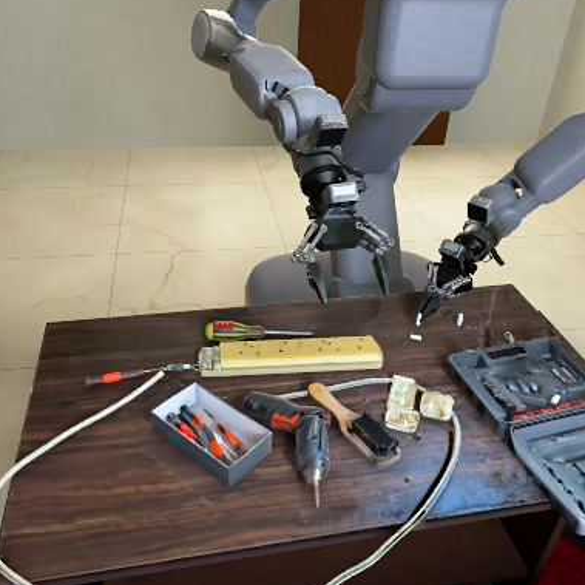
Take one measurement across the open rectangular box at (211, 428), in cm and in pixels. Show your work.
True size ≈ 9.4 cm
Opposite edges: (190, 458), (229, 406)
Size in the image = √((229 - 190)² + (458 - 406)²) = 65 px
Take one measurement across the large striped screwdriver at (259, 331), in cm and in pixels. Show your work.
True size ≈ 18.9 cm
Opposite edges: (205, 331), (311, 331)
Size in the image = 311 - 205 = 106 px
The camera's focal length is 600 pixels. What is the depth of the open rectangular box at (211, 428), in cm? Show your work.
Distance from the camera = focal length × true size / size in the image = 600 × 9.4 / 65 = 86.8 cm
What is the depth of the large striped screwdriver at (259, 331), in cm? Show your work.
Distance from the camera = focal length × true size / size in the image = 600 × 18.9 / 106 = 107.0 cm
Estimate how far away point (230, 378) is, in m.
0.980
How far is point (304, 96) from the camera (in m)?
0.871
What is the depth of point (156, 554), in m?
0.717
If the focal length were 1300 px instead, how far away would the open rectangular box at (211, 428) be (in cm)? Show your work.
Distance from the camera = focal length × true size / size in the image = 1300 × 9.4 / 65 = 188.0 cm
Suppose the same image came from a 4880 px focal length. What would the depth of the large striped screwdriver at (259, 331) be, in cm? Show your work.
Distance from the camera = focal length × true size / size in the image = 4880 × 18.9 / 106 = 870.1 cm
